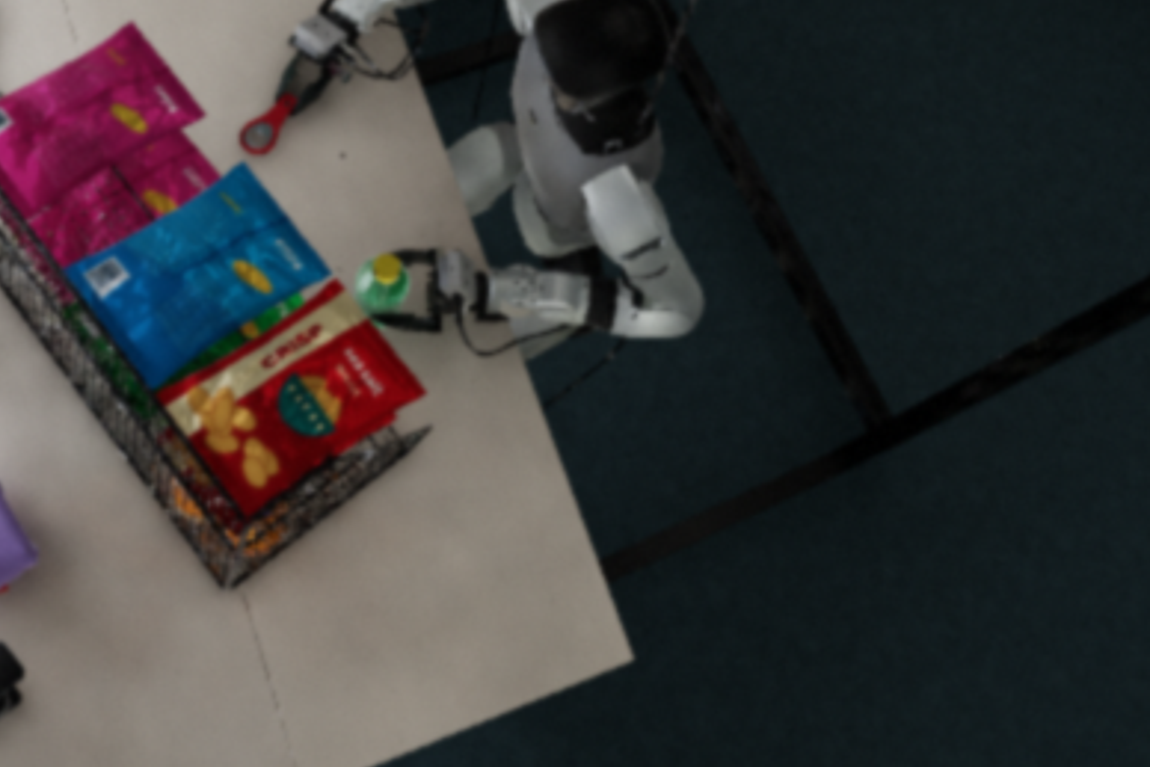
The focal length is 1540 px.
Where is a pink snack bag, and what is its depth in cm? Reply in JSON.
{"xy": [96, 134], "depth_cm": 152.4}
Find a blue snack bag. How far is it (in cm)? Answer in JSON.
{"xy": [143, 300], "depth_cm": 147.4}
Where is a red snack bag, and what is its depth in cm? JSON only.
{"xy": [324, 347], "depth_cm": 148.2}
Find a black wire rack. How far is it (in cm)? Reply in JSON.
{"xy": [238, 561], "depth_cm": 158.8}
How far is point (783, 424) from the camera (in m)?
2.786
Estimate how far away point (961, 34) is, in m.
3.173
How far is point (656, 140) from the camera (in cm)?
173.9
